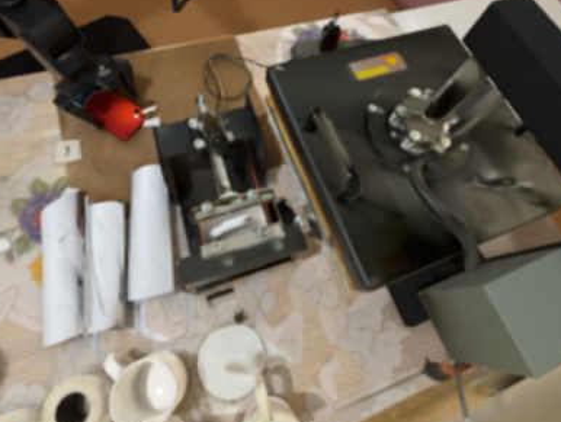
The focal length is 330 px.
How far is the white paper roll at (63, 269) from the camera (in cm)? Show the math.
Physical size ≈ 22.1 cm
Edge pixels: (62, 196), (64, 340)
Size in pixels = √((64 − 62)² + (340 − 196)²) = 144 px
Depth = focal length × physical size / size in pixels = 330 × 22.1 / 144 = 50.6 cm
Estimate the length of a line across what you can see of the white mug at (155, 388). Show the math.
Physical size ≈ 9.6 cm
Edge pixels: (110, 394), (185, 385)
Size in pixels = √((185 − 110)² + (394 − 385)²) = 76 px
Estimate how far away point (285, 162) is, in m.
0.680
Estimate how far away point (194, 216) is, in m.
0.465
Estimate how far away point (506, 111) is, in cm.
57.2
